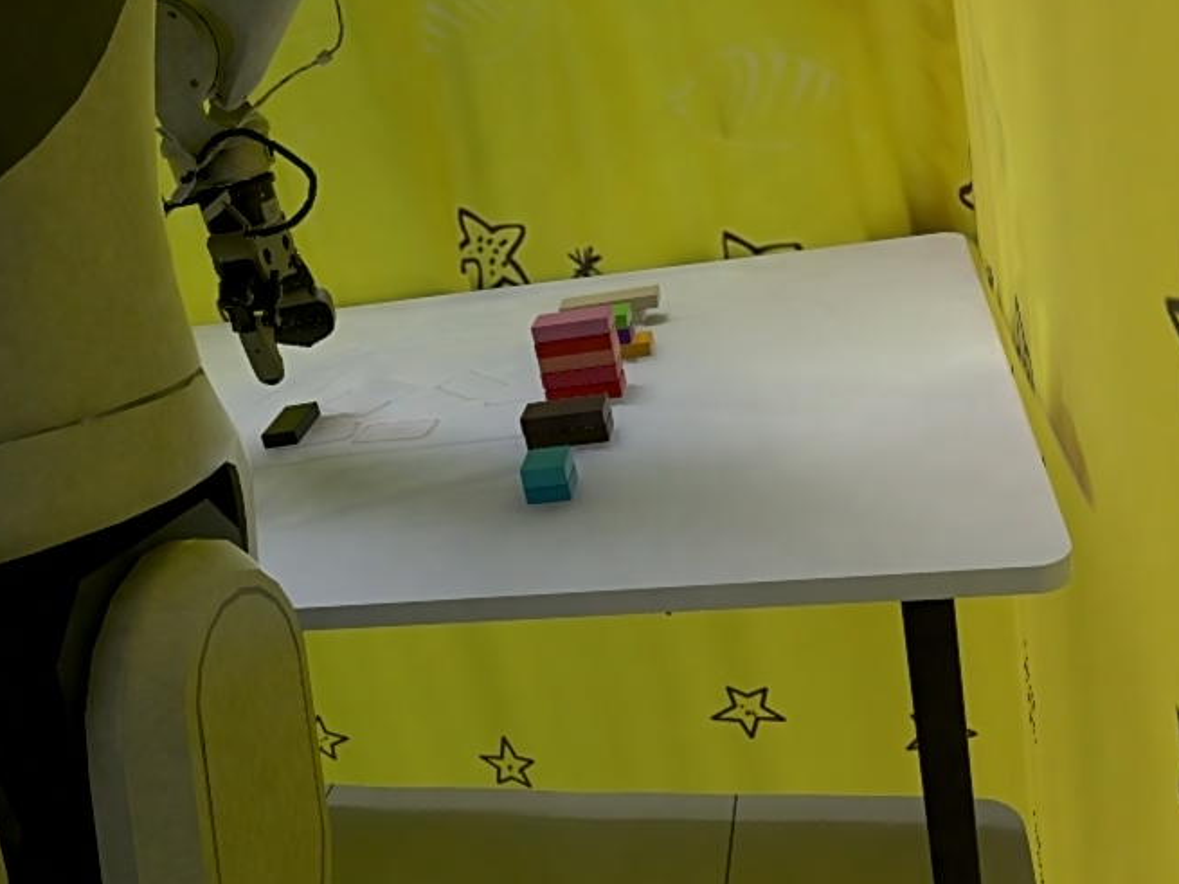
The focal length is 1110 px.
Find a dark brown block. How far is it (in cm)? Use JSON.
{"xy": [571, 416], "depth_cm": 76.8}
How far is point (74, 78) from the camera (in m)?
0.403
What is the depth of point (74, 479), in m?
0.391
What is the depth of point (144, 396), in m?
0.431
